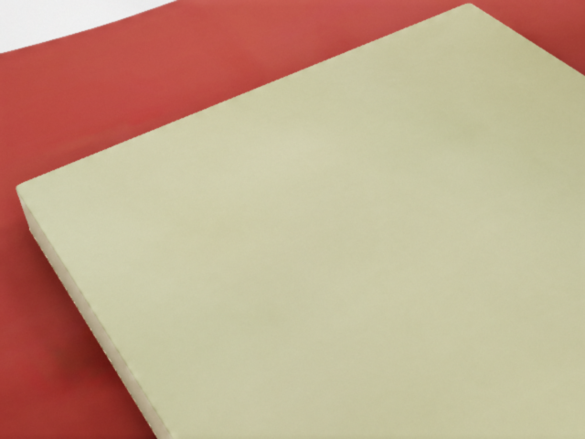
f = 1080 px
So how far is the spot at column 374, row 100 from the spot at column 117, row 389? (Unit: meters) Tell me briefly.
Just about 0.145 metres.
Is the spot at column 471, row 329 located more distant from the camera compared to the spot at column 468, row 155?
no
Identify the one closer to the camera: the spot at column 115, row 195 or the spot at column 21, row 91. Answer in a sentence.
It's the spot at column 115, row 195.
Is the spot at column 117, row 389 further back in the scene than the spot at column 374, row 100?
no
